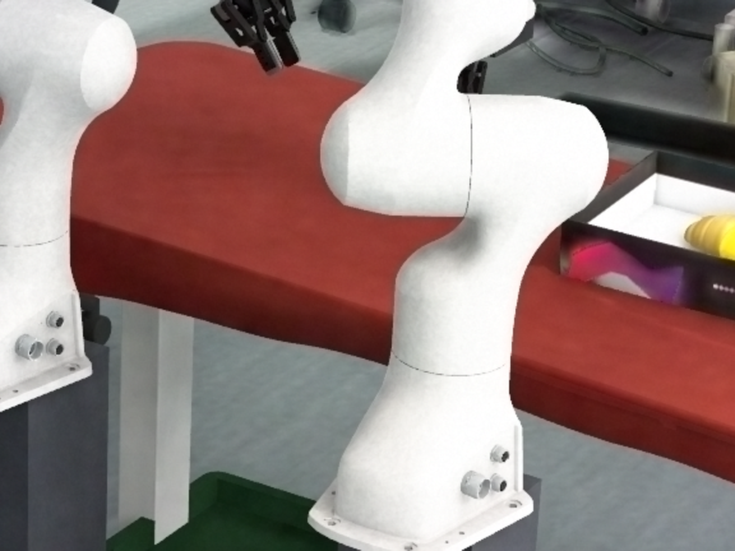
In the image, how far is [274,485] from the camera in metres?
4.261

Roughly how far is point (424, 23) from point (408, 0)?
3.4 centimetres

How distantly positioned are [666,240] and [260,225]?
465mm

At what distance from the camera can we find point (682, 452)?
2.861 m

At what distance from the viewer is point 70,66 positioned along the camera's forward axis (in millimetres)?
2669

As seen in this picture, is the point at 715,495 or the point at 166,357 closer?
the point at 166,357

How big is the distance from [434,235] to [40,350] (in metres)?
0.605

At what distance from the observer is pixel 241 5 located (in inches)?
129.30

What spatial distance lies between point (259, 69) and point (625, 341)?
90.7 cm

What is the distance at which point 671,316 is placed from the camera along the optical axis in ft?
10.003

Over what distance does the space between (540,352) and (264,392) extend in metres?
1.646

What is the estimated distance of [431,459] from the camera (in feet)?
8.336

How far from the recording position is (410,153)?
2.473m

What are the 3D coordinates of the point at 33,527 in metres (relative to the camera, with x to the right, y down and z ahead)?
(-0.339, 0.256, 2.868)

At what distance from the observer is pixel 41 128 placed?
2.716 meters

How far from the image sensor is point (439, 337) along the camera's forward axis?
254.5 centimetres

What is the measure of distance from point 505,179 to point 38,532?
2.284ft

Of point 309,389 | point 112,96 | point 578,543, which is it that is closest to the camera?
point 112,96

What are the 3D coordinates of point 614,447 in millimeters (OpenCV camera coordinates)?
(388, 269, 4437)

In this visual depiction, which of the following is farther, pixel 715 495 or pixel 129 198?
pixel 715 495

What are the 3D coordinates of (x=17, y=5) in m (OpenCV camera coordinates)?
(-0.336, -0.259, 2.704)

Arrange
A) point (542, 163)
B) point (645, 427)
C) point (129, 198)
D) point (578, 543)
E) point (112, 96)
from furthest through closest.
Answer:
1. point (578, 543)
2. point (129, 198)
3. point (645, 427)
4. point (112, 96)
5. point (542, 163)

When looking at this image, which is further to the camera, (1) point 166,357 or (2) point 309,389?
(2) point 309,389
